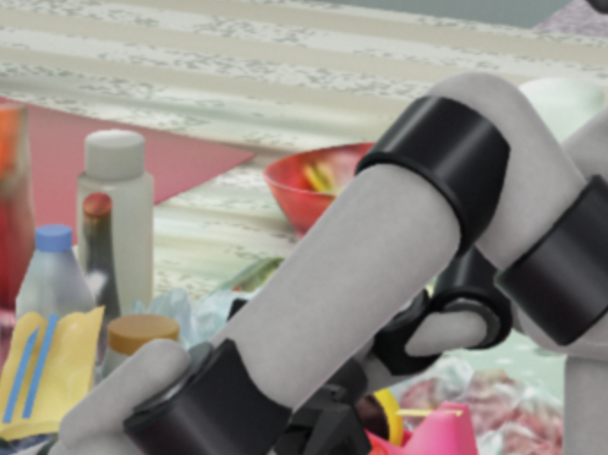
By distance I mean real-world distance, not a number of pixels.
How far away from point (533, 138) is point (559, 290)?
0.096m

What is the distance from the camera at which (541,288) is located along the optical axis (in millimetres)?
3192

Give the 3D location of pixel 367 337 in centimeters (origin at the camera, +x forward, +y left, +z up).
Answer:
(314.3, -3.9, -6.7)

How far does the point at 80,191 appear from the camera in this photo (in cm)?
452.8

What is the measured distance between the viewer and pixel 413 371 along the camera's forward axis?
382.5 cm

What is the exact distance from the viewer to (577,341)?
130.25 inches

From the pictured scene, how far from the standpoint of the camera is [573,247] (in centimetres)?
318.2

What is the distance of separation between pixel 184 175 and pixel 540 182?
6.261 ft

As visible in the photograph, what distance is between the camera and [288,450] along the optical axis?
379.5 cm

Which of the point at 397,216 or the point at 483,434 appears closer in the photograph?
the point at 397,216

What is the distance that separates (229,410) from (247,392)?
0.017 metres

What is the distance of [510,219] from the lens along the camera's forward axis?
3.191 metres

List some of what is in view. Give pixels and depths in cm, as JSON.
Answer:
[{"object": "yellow snack bag", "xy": [46, 358], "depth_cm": 415.3}]

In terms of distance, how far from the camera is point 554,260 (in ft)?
10.443

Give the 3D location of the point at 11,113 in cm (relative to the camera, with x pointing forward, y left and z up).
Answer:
(443.2, 25.2, 9.8)

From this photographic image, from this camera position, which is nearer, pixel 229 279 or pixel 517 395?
pixel 517 395

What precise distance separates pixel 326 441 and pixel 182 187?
1.342m

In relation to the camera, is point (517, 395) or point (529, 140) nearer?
point (529, 140)
